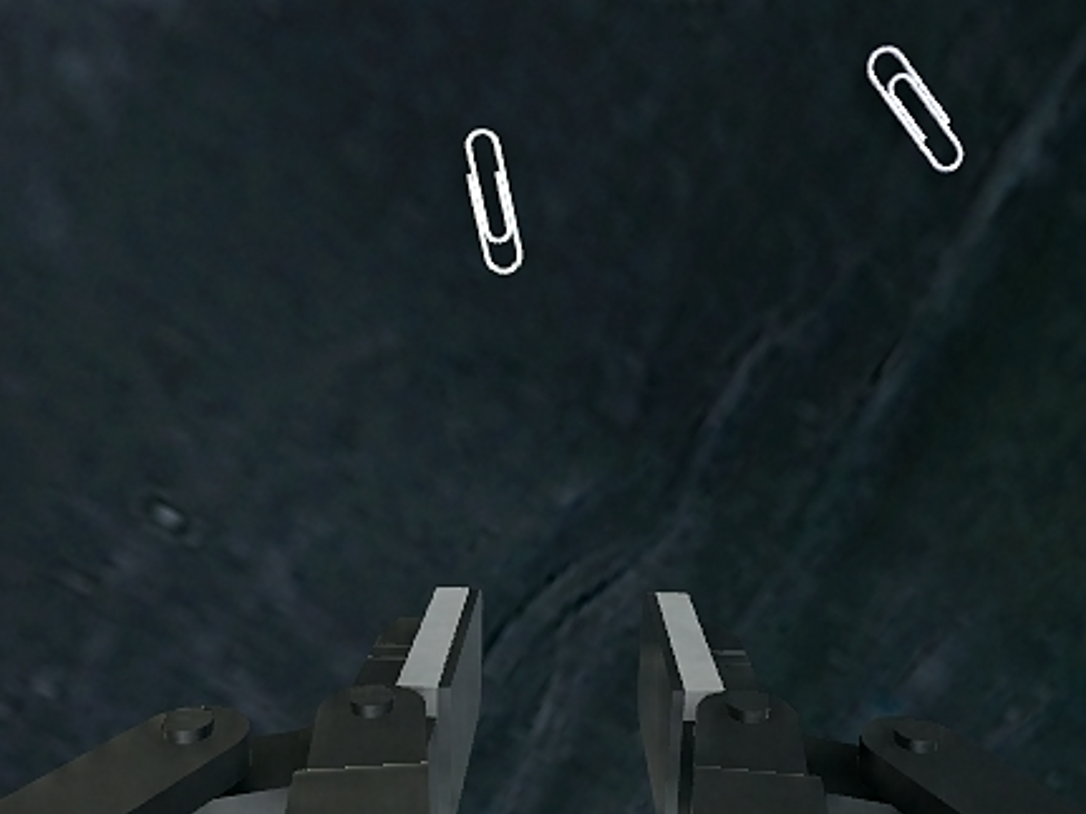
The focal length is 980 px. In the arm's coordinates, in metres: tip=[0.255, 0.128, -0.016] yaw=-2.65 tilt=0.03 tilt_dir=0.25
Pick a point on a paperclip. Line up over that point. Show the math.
Paperclip: pixel (931, 104)
Spot straight below the gripper: (571, 538)
Error right in the image ≈ 0.068 m
Error up in the image ≈ 0.093 m
Image right, in the arm's axes = (cos(yaw), sin(yaw)) = (cos(-2.65), sin(-2.65)) = (-0.882, -0.472)
Image up, in the arm's axes = (-sin(yaw), cos(yaw)) = (0.472, -0.882)
Move = error right × image right + error up × image up = 0.068 × (-0.882, -0.472) + 0.093 × (0.472, -0.882) = (-0.016, -0.114) m
New position = tip + move = (0.255, 0.128) + (-0.016, -0.114) = (0.239, 0.014) m
Distance to move = √((-0.016)² + (-0.114)²) = 0.115 m
Lined up before moving (within 0.02 m)? 0.115 ≥ 0.02, so no
